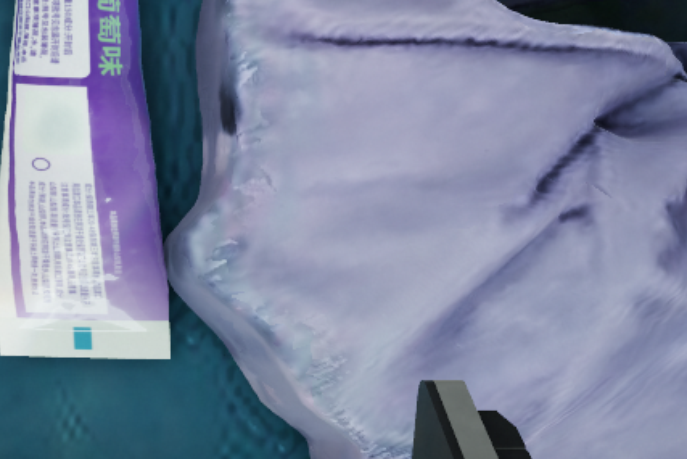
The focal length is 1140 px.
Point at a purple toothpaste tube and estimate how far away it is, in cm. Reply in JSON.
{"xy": [86, 281], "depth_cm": 33.0}
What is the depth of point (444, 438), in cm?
17.4
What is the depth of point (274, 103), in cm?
29.3
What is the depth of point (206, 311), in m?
0.330
